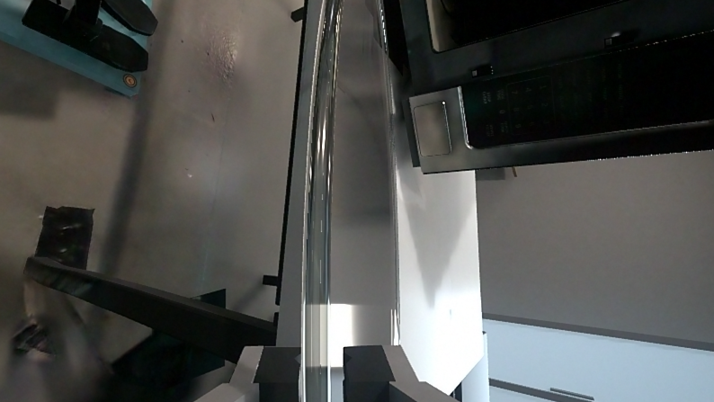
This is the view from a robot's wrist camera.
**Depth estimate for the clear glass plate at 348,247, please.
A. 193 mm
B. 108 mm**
B. 108 mm

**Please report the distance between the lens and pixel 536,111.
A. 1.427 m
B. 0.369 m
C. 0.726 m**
B. 0.369 m

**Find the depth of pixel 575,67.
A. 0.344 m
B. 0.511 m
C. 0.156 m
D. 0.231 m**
A. 0.344 m

